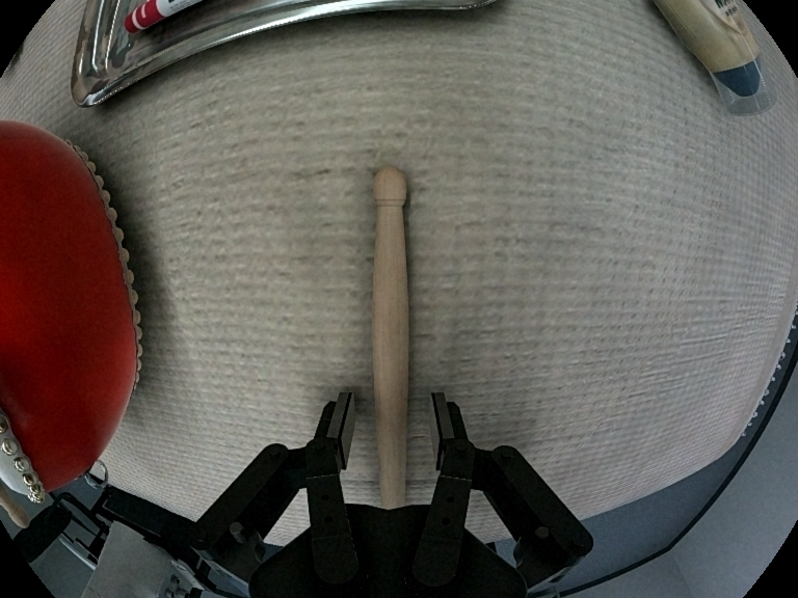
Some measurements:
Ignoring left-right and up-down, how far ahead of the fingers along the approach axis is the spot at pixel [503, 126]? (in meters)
0.010 m
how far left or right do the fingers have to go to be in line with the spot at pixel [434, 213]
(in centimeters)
2.0 cm to the right
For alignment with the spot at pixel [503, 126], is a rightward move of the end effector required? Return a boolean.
True
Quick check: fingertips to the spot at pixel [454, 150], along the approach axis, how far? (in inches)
0.4 in
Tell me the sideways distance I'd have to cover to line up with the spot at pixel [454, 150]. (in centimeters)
2.8 cm to the right
